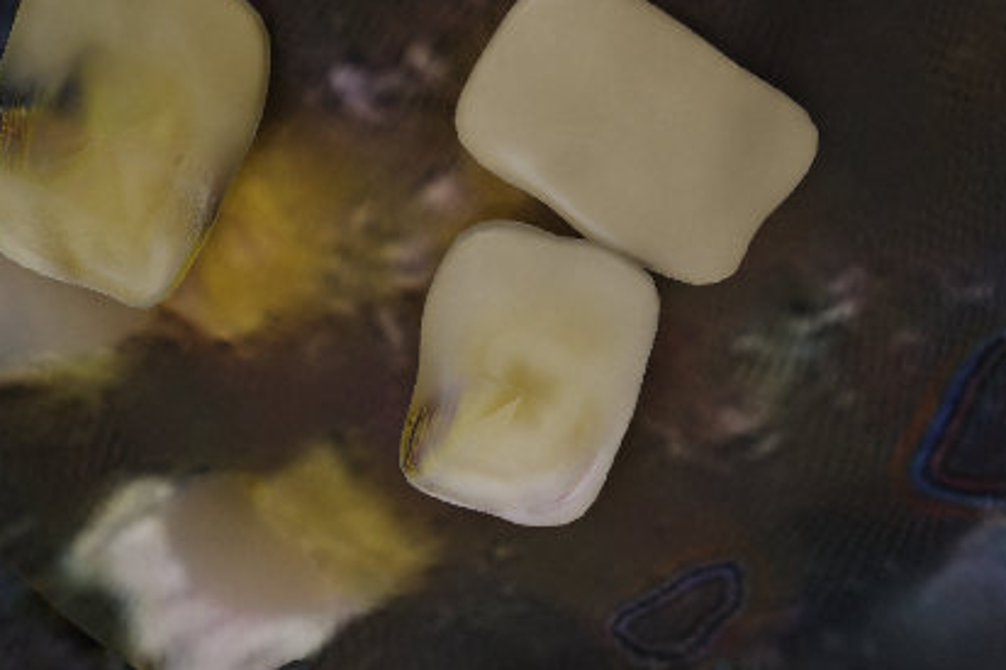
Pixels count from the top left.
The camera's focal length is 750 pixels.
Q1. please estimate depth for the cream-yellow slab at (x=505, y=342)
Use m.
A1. That's 0.171 metres.

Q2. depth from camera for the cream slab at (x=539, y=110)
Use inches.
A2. The camera is 6.2 inches from the cream slab at (x=539, y=110).

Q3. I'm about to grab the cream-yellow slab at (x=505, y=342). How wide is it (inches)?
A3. The cream-yellow slab at (x=505, y=342): about 2.1 inches.

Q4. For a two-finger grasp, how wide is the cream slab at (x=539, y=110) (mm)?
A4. That'd be about 48 millimetres.

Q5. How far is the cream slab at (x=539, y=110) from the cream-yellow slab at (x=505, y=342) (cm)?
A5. approx 5.3 centimetres

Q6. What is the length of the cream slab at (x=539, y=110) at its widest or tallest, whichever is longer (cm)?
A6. 7.2 centimetres.

